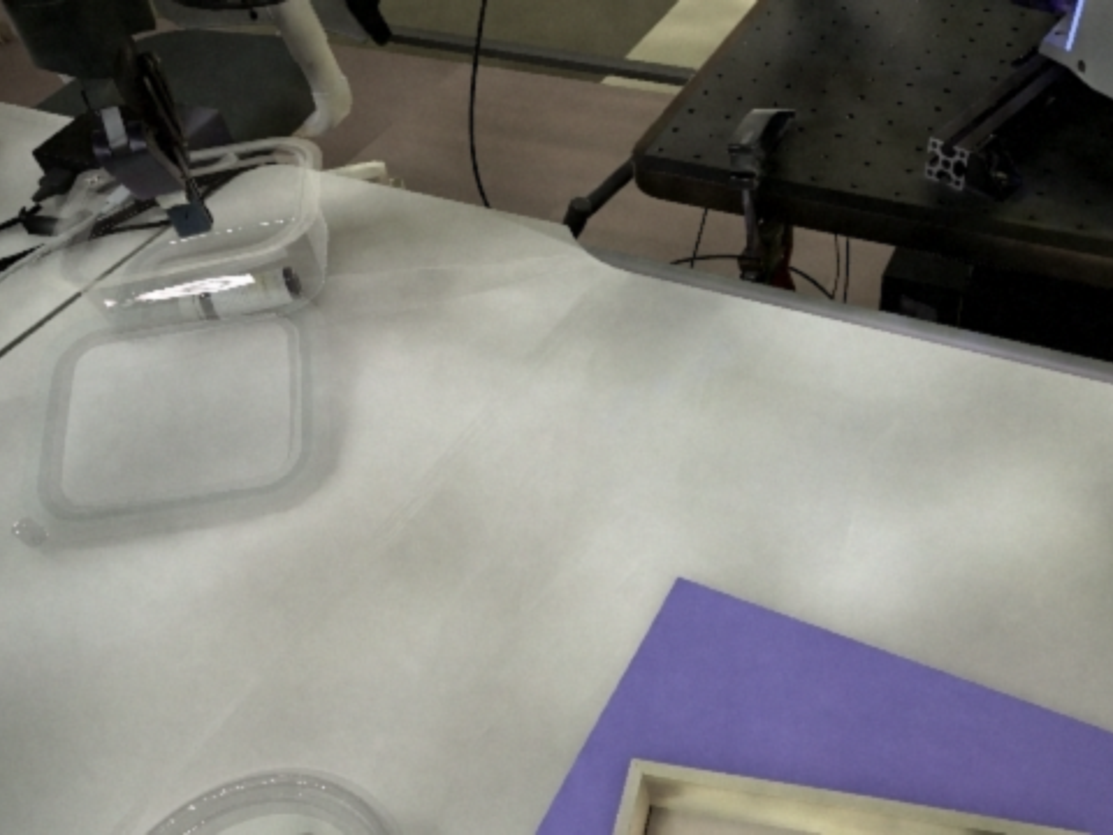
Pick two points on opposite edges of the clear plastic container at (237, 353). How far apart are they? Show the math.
Actual span ≈ 16.8 cm
Edges: (51, 342), (326, 342)
Span in pixels = 326 - 51 = 275 px
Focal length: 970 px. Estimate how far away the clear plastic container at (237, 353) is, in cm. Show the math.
Distance from the camera = focal length * actual span / span in pixels = 970 * 16.8 / 275 = 59.3 cm
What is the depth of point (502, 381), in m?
0.620
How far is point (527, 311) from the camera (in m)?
0.666
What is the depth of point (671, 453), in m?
0.566
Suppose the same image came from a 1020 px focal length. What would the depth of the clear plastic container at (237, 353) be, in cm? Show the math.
Distance from the camera = focal length * actual span / span in pixels = 1020 * 16.8 / 275 = 62.3 cm
